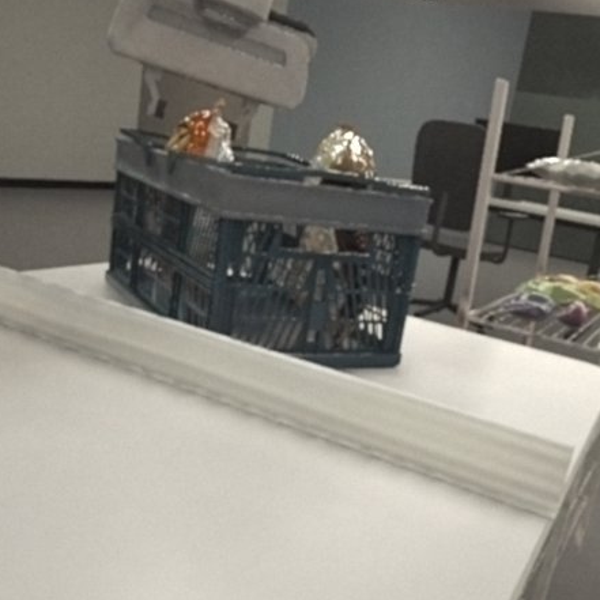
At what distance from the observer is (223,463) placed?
0.446 meters

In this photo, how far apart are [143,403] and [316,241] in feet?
0.879

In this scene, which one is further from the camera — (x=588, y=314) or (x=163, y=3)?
(x=588, y=314)

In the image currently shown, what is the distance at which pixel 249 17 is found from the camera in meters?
0.771

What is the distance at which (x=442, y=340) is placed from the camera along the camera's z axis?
831mm

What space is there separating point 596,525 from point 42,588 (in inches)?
82.91

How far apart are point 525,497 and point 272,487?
0.501 ft

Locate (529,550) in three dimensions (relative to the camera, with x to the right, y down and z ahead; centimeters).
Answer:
(12.3, 13.4, 39.5)

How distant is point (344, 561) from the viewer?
0.359 meters

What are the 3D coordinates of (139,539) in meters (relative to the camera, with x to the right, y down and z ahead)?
(-0.075, 0.112, 0.353)

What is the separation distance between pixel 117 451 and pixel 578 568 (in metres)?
1.740

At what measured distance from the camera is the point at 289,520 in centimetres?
39.0

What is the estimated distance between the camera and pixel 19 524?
0.351 m

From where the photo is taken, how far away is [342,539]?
1.243ft

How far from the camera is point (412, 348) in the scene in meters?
0.775

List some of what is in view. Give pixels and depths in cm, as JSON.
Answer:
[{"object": "white divider strip", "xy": [238, 365], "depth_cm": 53.6}, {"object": "dark blue crate", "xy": [219, 308], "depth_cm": 59.4}]

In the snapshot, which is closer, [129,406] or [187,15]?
[129,406]

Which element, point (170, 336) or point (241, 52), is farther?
point (241, 52)
